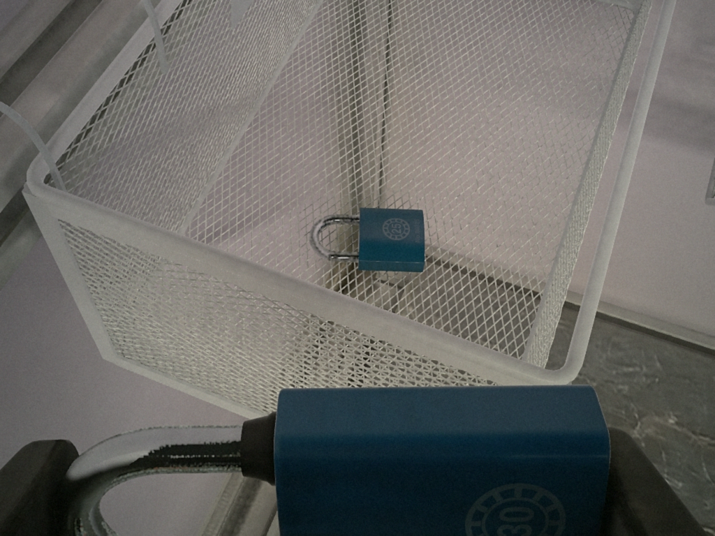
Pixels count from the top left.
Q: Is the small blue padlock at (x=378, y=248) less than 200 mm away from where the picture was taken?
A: No
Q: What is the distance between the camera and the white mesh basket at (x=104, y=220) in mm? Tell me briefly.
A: The distance between the lens and the white mesh basket at (x=104, y=220) is 190 mm.
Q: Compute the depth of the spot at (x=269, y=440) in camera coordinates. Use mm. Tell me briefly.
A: Along the camera's viewing axis, the spot at (x=269, y=440) is 84 mm out.
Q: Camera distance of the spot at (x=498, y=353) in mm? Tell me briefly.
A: Seen from the camera, the spot at (x=498, y=353) lies at a depth of 178 mm.
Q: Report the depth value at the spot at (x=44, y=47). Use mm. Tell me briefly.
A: From where the picture was taken, the spot at (x=44, y=47) is about 224 mm away.
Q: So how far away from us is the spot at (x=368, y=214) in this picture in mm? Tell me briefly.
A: The estimated depth of the spot at (x=368, y=214) from the camera is 300 mm.
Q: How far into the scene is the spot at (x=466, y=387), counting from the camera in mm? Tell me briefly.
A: In this image, the depth of the spot at (x=466, y=387) is roughly 87 mm.
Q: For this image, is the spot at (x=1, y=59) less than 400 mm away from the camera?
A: Yes
